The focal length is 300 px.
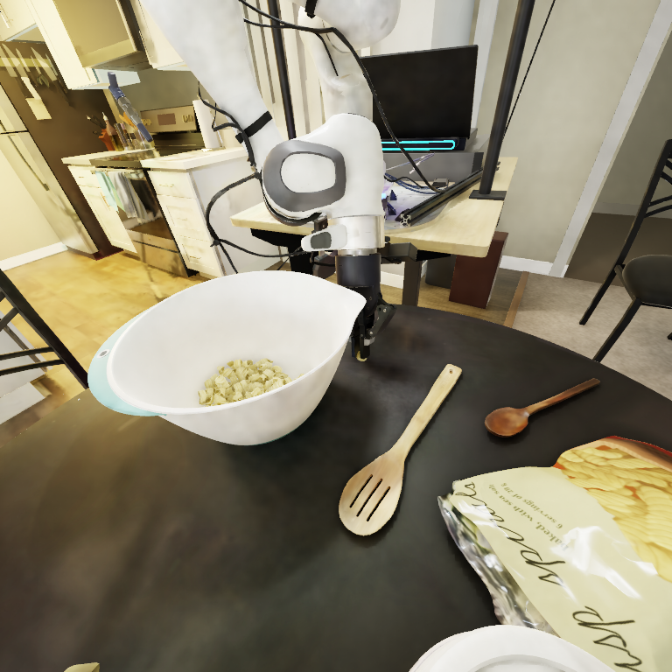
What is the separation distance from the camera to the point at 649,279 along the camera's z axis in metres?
1.203

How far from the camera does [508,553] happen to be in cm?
25.9

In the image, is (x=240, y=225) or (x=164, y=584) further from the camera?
(x=240, y=225)

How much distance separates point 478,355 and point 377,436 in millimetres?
246

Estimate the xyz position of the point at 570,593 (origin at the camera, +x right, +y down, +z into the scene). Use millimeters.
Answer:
(180, 198, 228)

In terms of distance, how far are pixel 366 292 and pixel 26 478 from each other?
1.776 feet

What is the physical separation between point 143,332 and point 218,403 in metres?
0.146

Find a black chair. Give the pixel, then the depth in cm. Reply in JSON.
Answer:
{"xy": [22, 304], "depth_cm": 75.4}

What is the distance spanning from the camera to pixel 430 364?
1.695ft

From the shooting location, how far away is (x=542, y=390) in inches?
17.91

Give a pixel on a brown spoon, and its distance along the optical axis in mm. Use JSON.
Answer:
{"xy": [515, 422], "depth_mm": 409}

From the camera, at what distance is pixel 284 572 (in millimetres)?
301

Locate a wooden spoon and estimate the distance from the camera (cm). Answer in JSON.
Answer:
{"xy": [380, 469], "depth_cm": 36.9}

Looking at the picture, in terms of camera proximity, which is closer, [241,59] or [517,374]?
[241,59]

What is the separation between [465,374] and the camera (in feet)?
1.613

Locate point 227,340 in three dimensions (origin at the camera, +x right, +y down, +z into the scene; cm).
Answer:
(-18.5, 0.8, 50.3)

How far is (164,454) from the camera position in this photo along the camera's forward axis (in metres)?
0.417

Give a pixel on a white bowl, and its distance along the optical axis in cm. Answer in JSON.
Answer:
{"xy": [234, 305], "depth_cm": 49.7}

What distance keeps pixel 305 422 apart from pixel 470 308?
1.809 meters

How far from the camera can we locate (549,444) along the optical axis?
15.19 inches

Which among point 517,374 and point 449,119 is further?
point 449,119
